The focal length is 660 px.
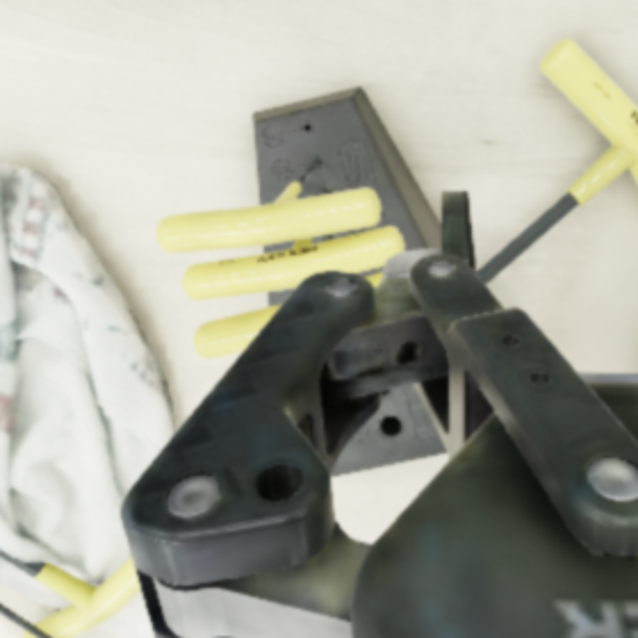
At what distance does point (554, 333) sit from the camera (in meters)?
0.369

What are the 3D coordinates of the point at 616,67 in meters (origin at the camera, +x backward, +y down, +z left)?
(-0.286, -0.123, -0.146)

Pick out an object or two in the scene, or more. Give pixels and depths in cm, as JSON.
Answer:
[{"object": "white printed cloth", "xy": [3, 267], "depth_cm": 36.4}]

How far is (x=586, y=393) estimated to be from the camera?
8.3cm

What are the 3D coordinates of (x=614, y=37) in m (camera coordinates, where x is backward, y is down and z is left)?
(-0.279, -0.135, -0.142)

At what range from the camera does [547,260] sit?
13.59 inches

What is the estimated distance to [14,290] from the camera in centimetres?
37.8

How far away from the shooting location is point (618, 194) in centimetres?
32.0

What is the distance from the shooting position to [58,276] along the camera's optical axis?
1.193ft

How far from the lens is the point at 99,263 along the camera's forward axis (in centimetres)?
37.0

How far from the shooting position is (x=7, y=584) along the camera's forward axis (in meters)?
0.493
